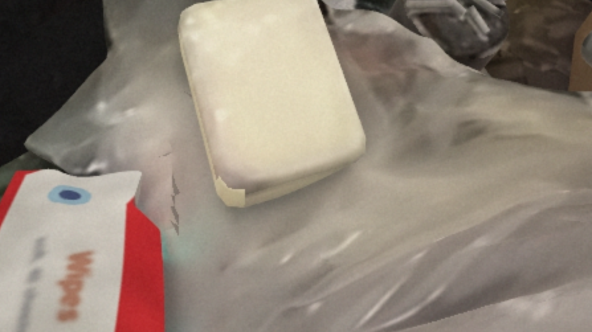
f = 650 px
<question>Compute the depth of the cream white block at pixel (293,74) in camera coordinates. I need it in metres. A rough figure will do. Leave out the unit.</question>
<answer>0.35</answer>
<question>Compute the depth of point (482,159) in camera coordinates. I need it in metres. A rough figure will do. Leave out the unit.</question>
<answer>0.31</answer>
<question>Compute the depth of point (329,177) in camera coordinates. I need it in metres. A rough figure will do. Leave out the unit.</question>
<answer>0.34</answer>
